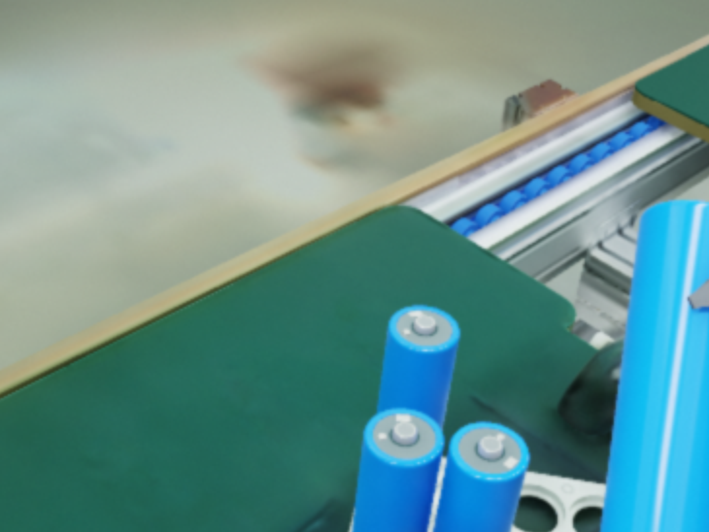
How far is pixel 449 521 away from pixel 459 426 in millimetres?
210

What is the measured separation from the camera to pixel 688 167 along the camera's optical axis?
1.254 metres

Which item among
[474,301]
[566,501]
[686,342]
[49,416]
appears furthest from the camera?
[474,301]

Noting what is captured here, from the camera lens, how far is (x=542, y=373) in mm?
808

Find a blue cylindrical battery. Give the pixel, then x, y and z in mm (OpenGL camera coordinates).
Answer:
(438, 332), at (46, -37, -607)

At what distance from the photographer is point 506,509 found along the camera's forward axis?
0.538 m

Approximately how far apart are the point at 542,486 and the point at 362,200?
359 mm

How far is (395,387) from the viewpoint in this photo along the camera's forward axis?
2.021ft

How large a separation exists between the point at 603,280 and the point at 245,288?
461mm

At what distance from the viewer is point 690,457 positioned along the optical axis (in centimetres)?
35.9

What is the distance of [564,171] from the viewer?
1.090 meters

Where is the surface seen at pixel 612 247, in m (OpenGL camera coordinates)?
(0.277, 0.020, -1.169)

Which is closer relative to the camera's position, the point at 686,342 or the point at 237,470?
the point at 686,342

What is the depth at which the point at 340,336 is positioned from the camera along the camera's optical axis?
82.3 cm

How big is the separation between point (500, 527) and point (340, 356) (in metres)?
0.281

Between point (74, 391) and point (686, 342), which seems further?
point (74, 391)

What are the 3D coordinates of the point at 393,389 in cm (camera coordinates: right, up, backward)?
(2.2, -6.9, -61.8)

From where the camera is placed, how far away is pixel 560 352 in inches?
32.63
